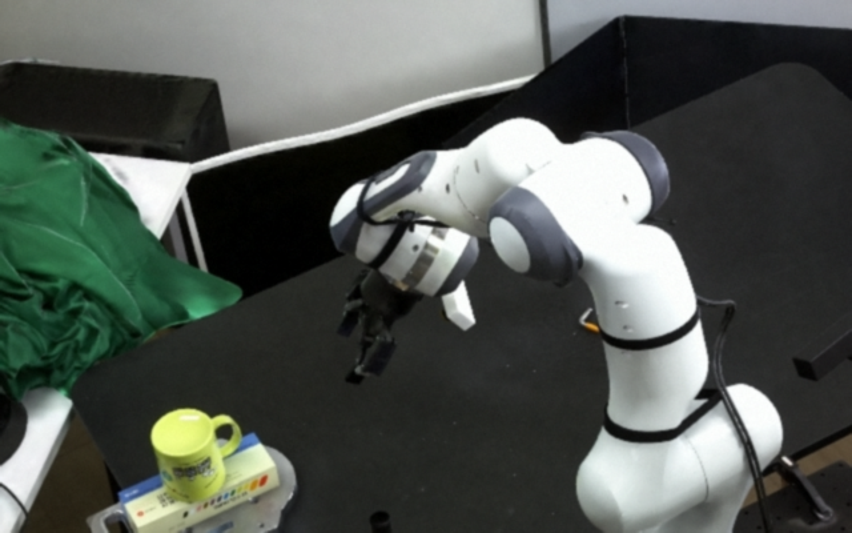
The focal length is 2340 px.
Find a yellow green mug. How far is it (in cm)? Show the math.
Location: (187, 452)
Opposite edges: (195, 409), (195, 502)
Size in the image = 502 - 409 = 93 px
Real size ≈ 12.5 cm
Distance = focal length · real size / size in the image = 2340 · 12.5 / 93 = 314.5 cm
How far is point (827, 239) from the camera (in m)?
3.462
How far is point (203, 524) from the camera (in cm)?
315.7
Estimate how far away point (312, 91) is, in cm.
443.2
